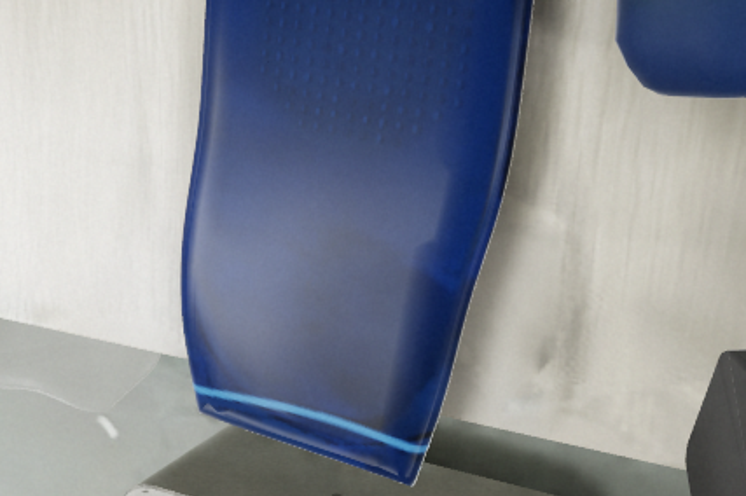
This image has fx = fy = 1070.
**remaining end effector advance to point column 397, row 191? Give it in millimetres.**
Point column 397, row 191 is 154 mm ahead.

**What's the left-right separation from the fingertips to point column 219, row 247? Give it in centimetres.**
Should be 2.5 cm left.

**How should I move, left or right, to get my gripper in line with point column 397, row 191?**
Right, that's it.

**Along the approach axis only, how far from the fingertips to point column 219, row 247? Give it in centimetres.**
Around 16.8 cm forward.

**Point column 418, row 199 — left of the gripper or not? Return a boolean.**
False

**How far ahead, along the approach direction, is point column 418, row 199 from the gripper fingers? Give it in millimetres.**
About 151 mm along the axis.

